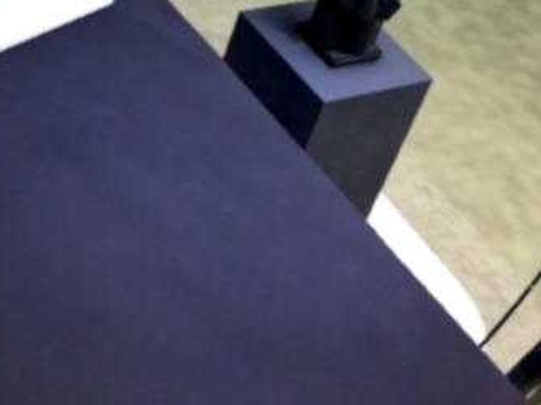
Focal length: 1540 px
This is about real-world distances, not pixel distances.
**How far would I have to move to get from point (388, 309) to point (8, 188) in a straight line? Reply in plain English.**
Point (8, 188) lies at a distance from point (388, 309) of about 312 mm.

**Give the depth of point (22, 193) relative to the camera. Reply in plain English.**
From where the picture was taken, point (22, 193) is about 1189 mm away.

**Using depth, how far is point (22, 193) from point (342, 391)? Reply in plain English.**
The Euclidean distance from point (22, 193) to point (342, 391) measures 291 mm.

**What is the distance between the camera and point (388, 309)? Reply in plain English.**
In camera coordinates, point (388, 309) has a depth of 1219 mm.

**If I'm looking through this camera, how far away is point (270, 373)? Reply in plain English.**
From the look of it, point (270, 373) is 1126 mm from the camera.

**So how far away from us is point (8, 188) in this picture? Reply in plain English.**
Relative to the camera, point (8, 188) sits at a depth of 1189 mm.

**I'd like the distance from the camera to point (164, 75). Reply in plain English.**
Point (164, 75) sits 1360 mm from the camera.

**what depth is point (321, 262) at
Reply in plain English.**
Point (321, 262) has a depth from the camera of 1237 mm.

